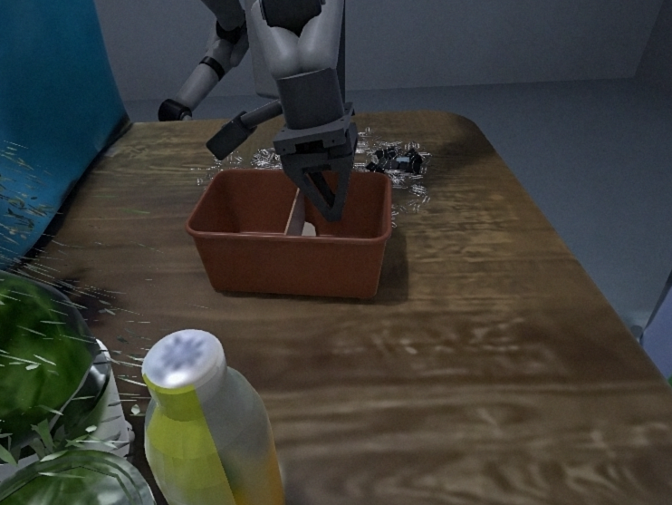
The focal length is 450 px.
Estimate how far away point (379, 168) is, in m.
0.692
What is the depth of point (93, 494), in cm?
21.4
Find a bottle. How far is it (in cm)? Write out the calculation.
Location: (196, 478)
Edge pixels: (164, 495), (275, 449)
Apparent span = √((275 − 164)² + (495 − 449)²) = 120 px
Actual span ≈ 6.3 cm
Distance = focal length × actual span ÷ apparent span = 450 × 6.3 ÷ 120 = 23.6 cm
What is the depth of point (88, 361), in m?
0.249
